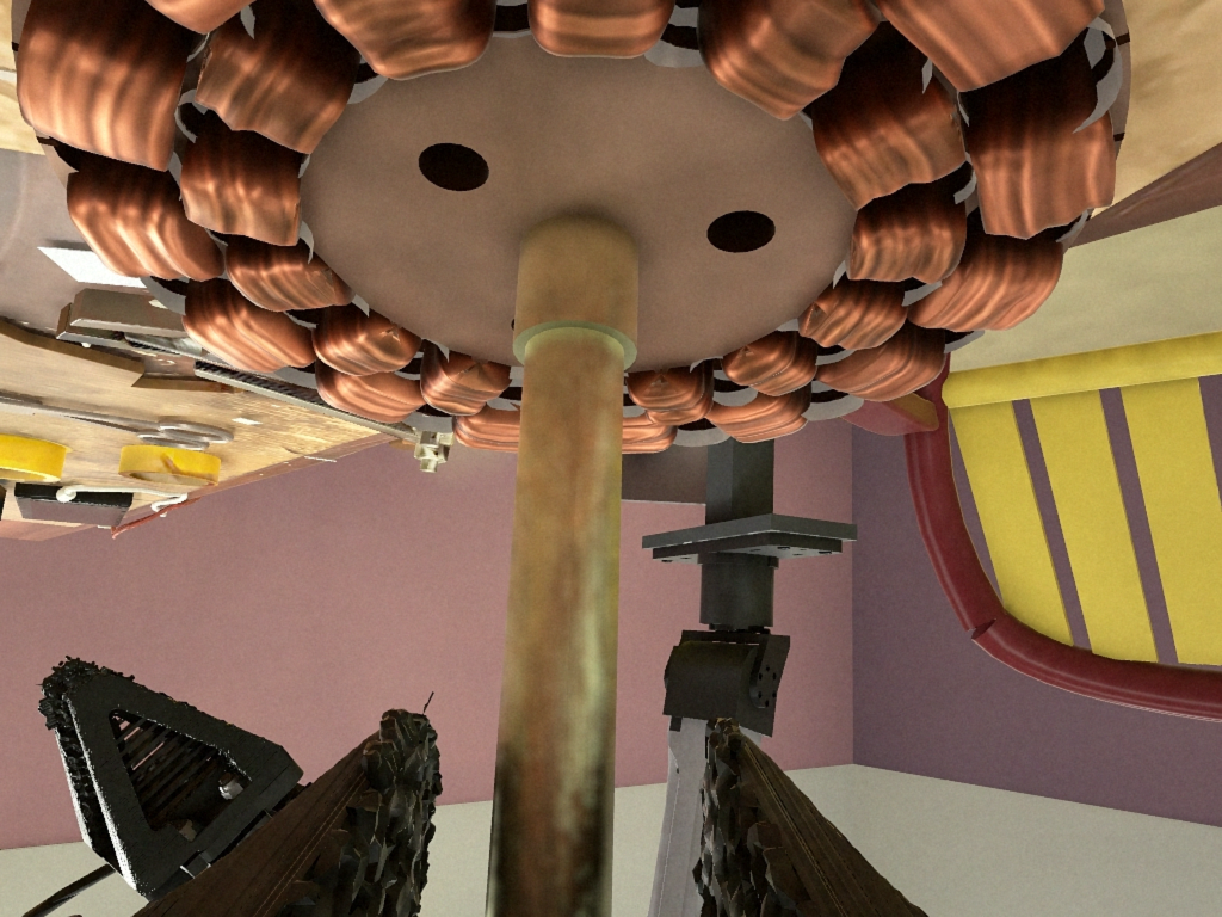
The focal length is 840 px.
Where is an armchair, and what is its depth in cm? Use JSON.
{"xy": [1013, 525], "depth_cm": 72.9}
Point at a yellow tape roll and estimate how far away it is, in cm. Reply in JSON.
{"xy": [164, 465], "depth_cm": 41.0}
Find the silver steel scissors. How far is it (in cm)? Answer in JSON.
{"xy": [189, 438], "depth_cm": 36.8}
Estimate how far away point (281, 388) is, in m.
0.257
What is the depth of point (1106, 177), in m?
0.094
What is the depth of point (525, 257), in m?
0.112
